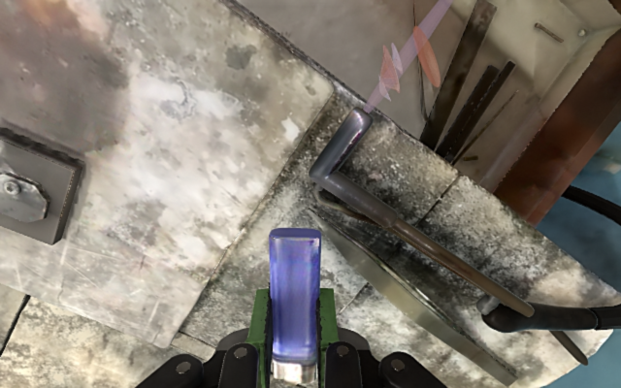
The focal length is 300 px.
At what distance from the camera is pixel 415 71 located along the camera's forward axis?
13.97 inches

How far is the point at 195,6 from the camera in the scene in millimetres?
147

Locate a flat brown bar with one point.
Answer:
(478, 17)

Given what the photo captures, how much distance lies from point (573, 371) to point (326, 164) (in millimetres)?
330

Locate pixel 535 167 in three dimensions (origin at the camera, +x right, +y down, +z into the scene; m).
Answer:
(0.253, -0.030, 0.341)

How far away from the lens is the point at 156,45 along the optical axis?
0.152m

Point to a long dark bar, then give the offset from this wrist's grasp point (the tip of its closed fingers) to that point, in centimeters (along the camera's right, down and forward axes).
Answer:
(466,131), offset (20.1, -13.4, 22.4)

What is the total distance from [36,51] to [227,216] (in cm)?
12.5

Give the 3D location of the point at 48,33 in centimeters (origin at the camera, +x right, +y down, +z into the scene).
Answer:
(-12.8, -7.9, 14.8)

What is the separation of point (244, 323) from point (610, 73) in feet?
1.425

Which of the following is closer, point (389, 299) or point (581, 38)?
point (389, 299)

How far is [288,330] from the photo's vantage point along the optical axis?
145 mm

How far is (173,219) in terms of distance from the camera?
185mm

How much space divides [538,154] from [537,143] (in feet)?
0.060

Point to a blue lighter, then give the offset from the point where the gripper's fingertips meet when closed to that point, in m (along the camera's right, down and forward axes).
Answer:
[303, 292], offset (0.004, -0.011, -0.015)

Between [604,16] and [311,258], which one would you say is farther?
[604,16]

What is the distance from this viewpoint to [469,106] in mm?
368

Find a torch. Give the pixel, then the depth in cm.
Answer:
[506, 308], 21.4 cm

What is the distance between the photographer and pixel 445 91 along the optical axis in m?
0.361

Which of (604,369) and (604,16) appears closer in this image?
(604,369)

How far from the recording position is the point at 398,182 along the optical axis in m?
0.197
